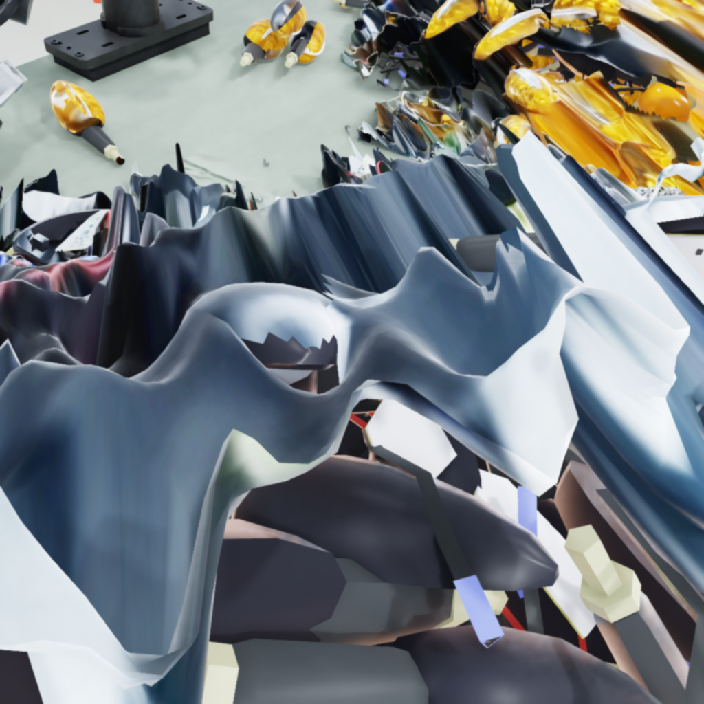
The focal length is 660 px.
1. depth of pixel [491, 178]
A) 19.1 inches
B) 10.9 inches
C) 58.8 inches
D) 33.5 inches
B)
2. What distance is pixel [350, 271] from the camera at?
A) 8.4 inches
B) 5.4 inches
A)
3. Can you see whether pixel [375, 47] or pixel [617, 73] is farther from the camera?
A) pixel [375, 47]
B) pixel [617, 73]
A)
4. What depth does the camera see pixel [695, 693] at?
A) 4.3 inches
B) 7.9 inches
A)
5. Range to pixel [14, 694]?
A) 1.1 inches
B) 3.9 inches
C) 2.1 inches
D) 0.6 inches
B)
